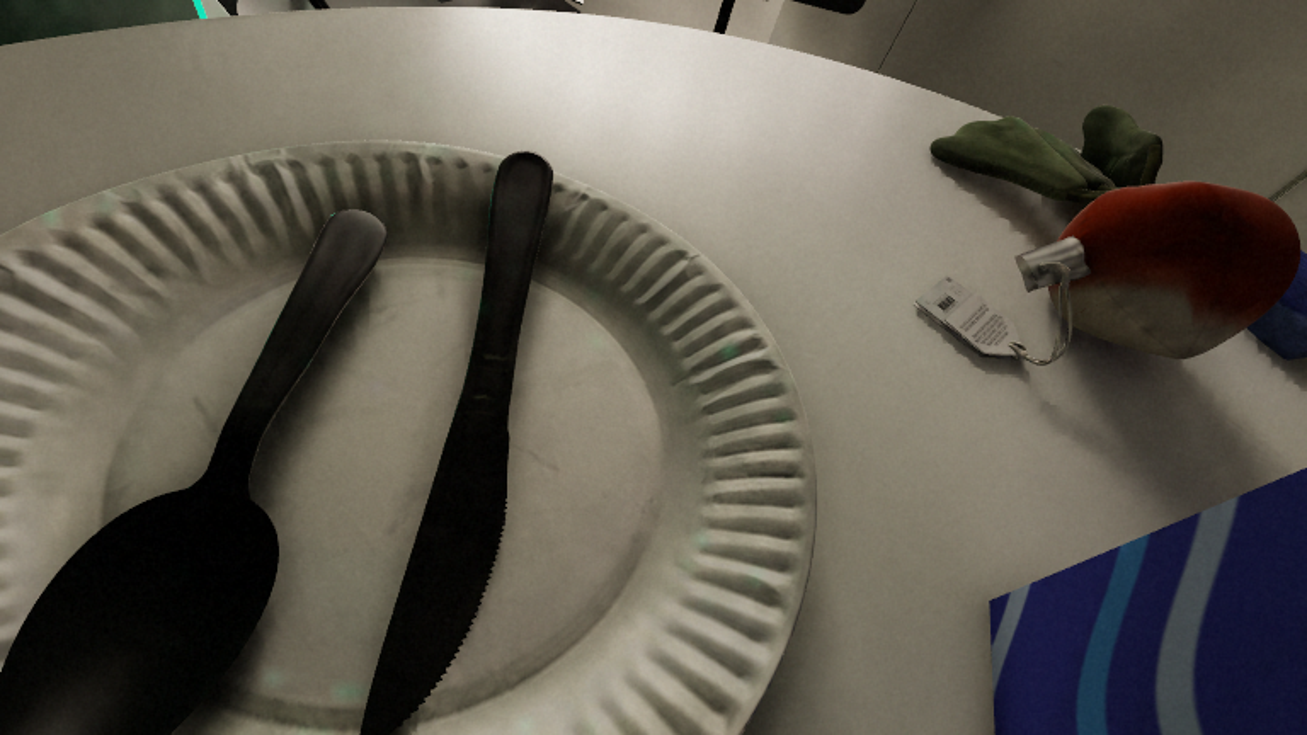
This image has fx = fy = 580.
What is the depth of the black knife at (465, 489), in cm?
18.0
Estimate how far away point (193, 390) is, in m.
0.16
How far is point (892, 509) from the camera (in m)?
0.19
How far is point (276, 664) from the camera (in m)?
0.12
